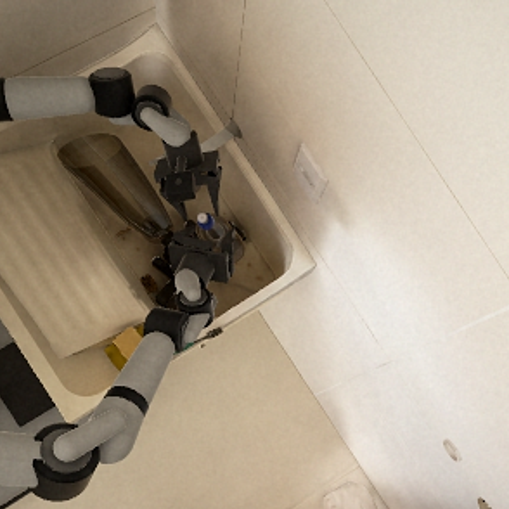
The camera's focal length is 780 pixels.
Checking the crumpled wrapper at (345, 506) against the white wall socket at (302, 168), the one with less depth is the white wall socket.
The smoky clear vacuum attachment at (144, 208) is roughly 0.11 m across.
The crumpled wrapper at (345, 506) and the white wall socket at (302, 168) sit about 1.33 m from each other.
